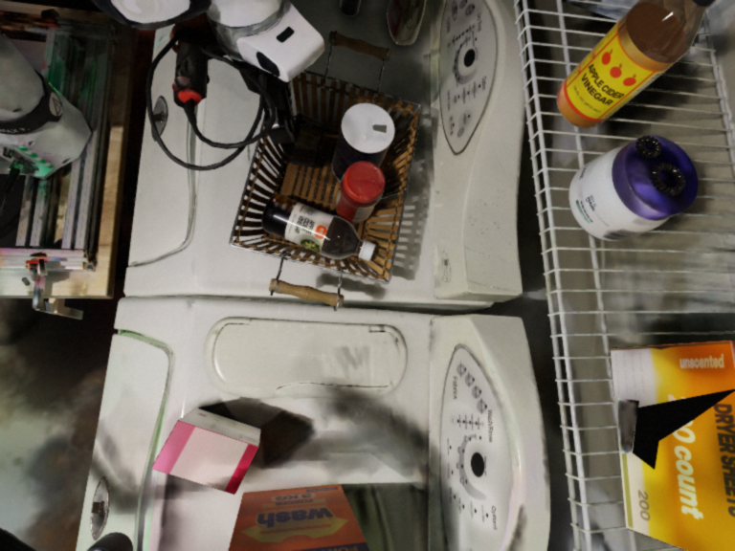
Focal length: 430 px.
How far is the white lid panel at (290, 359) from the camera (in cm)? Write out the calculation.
True size ≈ 33.5 cm
Endpoints: (204, 355), (406, 366)
Size in pixels = sqrt((406 - 204)^2 + (366 - 355)^2) = 202 px
Depth = focal length * true size / size in pixels = 430 * 33.5 / 202 = 71.3 cm
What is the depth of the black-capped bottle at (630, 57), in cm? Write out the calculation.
True size ≈ 6.9 cm
Endpoints: (606, 33), (653, 80)
Size in pixels = sqrt((653 - 606)^2 + (80 - 33)^2) = 66 px
Depth = focal length * true size / size in pixels = 430 * 6.9 / 66 = 45.0 cm
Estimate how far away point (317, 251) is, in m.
0.716
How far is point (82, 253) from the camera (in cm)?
79.8
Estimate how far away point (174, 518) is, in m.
0.649
